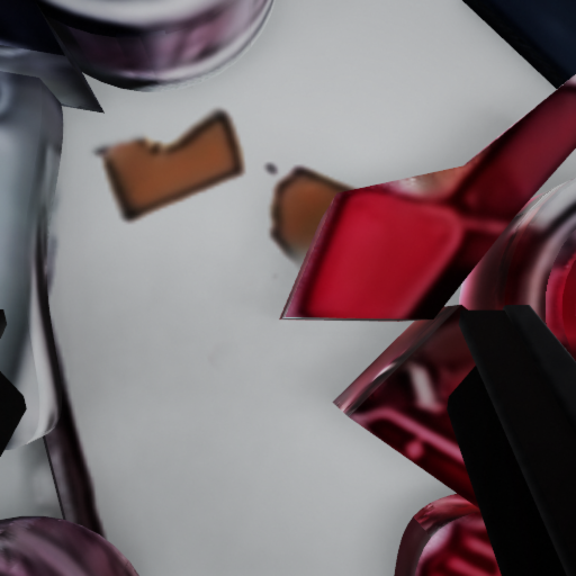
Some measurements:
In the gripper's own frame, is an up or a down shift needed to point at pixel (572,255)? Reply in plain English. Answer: In the gripper's own frame, pointing straight at pixel (572,255) requires the gripper to move down.
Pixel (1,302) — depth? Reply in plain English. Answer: Roughly 23 cm from the viewpoint.
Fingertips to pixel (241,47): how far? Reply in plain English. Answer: Around 16 cm to pixel (241,47).
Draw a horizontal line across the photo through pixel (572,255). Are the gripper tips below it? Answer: Yes.
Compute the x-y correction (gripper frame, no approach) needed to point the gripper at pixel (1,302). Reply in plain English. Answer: Shift 9 cm to the left and 4 cm down.
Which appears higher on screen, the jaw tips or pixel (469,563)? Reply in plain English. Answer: The jaw tips are higher in the photo.
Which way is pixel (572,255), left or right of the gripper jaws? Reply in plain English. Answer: Should be right.
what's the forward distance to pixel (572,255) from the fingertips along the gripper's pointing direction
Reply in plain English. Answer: Roughly 9 cm.
